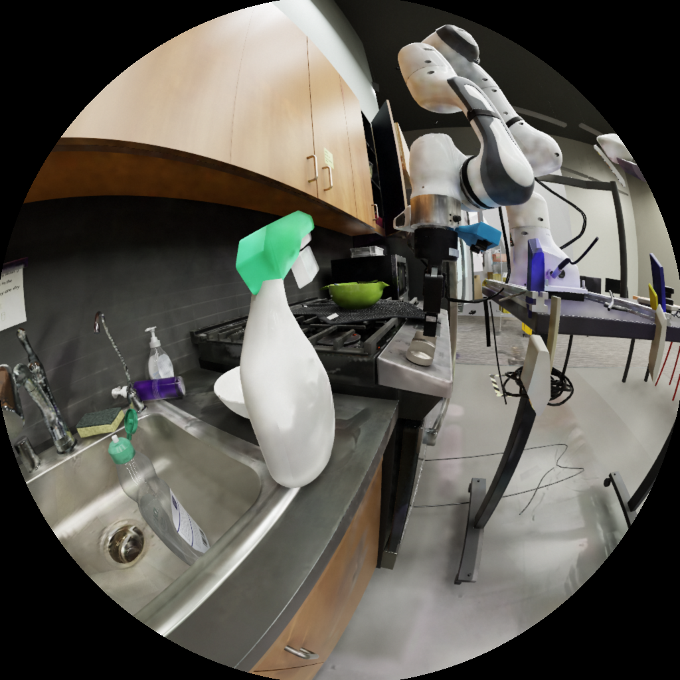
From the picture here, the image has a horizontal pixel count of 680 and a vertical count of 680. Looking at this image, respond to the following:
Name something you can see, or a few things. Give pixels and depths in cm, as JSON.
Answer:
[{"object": "cabinet door", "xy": [337, 584], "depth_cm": 26.1}, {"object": "stove knob", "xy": [420, 354], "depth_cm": 39.1}, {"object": "clear dish soap bottle", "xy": [143, 491], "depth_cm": 14.5}, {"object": "white spray bottle", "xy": [285, 413], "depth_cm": 19.9}, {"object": "black cloth", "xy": [382, 307], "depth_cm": 78.2}]

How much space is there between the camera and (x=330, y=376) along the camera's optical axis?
44.6cm

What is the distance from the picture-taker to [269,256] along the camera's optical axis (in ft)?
0.62

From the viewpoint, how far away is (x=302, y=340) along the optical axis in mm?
224

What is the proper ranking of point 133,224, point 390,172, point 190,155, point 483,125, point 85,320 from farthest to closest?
point 390,172 > point 133,224 > point 85,320 > point 190,155 > point 483,125

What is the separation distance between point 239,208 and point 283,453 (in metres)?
0.89

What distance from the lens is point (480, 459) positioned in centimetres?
115.4

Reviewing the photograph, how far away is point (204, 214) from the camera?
0.63 meters

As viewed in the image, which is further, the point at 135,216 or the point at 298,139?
the point at 298,139

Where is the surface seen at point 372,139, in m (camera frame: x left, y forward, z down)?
(-0.264, 1.423, -1.607)

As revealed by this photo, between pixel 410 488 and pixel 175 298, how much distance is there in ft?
2.60

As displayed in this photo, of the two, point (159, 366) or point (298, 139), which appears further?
point (298, 139)

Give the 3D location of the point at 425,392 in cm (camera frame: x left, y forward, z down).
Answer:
(-14.4, 37.4, 8.7)

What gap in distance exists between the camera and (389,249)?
5.572 ft

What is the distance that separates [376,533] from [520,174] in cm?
83.7

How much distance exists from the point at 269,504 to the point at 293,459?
0.06 m

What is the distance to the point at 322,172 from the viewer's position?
732mm

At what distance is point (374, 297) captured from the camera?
73.7 centimetres
